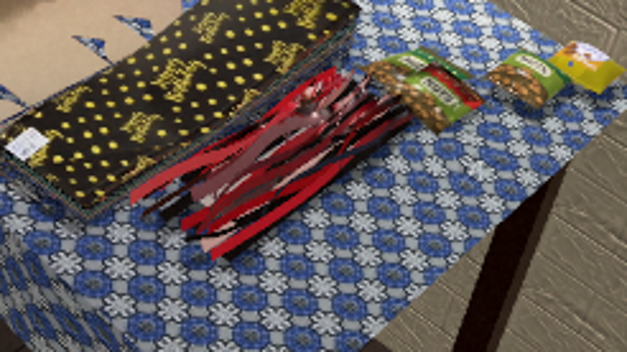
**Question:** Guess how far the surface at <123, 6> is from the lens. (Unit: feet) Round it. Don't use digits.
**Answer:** Six feet.

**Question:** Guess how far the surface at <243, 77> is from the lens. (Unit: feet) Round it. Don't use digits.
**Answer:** Six feet.

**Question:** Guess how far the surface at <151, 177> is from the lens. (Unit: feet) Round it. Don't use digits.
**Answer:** Five feet.

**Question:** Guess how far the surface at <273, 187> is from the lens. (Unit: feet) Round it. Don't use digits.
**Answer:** Five feet.

